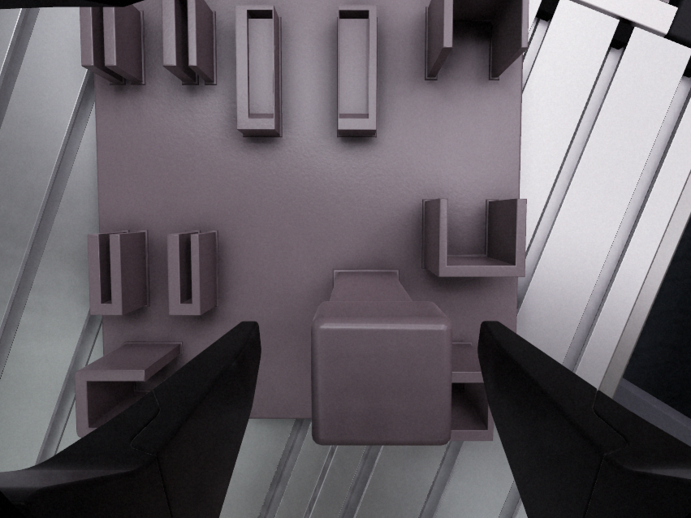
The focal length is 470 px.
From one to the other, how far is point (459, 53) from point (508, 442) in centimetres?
18.7

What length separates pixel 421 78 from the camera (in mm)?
226

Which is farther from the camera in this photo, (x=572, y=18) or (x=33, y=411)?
(x=33, y=411)

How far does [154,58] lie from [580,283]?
0.24 meters

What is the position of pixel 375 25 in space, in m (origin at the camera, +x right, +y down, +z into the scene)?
(0.014, -0.106, 0.209)

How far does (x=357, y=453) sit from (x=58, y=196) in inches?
8.21

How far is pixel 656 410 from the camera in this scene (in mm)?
512

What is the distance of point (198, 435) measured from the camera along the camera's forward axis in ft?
0.28

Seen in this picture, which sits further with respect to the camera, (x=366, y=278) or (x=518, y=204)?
(x=366, y=278)

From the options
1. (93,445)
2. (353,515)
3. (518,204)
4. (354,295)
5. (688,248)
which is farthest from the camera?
(688,248)

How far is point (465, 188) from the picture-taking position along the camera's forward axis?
0.756 ft

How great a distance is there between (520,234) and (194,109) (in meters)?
0.16

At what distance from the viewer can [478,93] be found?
0.741 feet

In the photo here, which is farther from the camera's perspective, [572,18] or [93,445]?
[572,18]

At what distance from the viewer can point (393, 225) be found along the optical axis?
0.764ft

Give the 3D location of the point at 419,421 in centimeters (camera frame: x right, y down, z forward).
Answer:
(1.5, 3.3, 9.7)

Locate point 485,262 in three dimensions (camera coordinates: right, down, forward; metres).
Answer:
(0.061, 0.001, 0.203)

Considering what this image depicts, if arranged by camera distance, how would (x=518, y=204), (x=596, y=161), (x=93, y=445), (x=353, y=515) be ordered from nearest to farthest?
(x=93, y=445) → (x=518, y=204) → (x=596, y=161) → (x=353, y=515)

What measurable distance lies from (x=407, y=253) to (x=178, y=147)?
0.410ft

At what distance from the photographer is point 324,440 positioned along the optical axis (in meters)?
0.10

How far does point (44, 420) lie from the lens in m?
0.25

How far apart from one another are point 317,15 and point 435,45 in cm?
6.3

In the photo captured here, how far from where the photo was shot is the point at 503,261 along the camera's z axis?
8.18 inches
